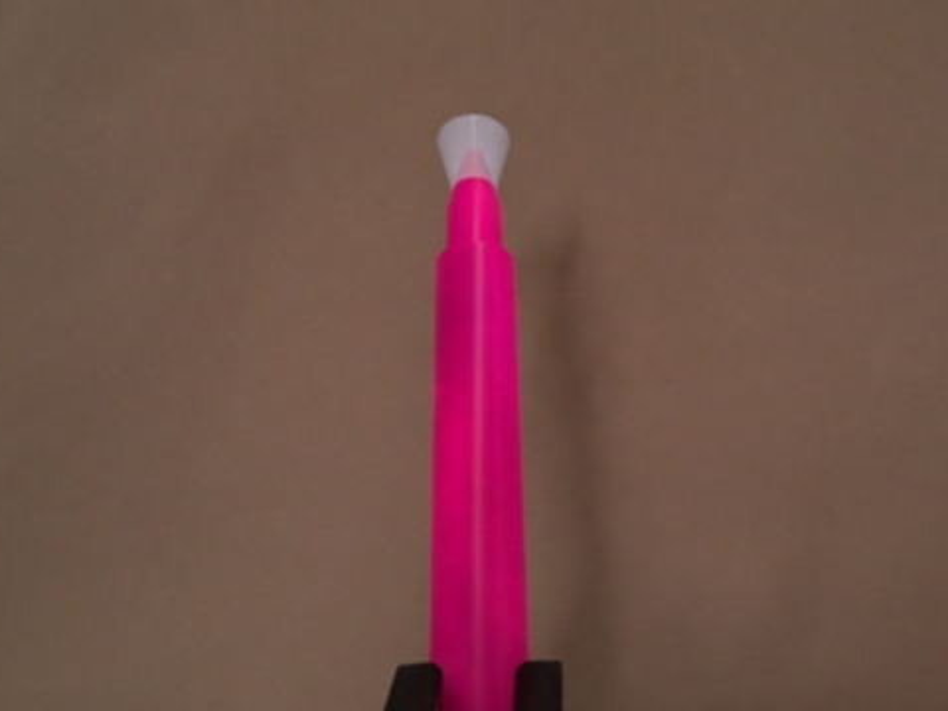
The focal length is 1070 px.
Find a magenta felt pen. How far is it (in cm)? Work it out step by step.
Pixel: (486, 336)
Edge pixels: (432, 412), (521, 412)
Size in the image = 521 - 432 = 89 px
True size ~ 1.5 cm
Distance from the camera = focal length * true size / size in the image = 1070 * 1.5 / 89 = 18.0 cm
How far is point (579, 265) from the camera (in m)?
0.275
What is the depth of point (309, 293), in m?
0.273
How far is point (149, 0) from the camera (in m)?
0.319
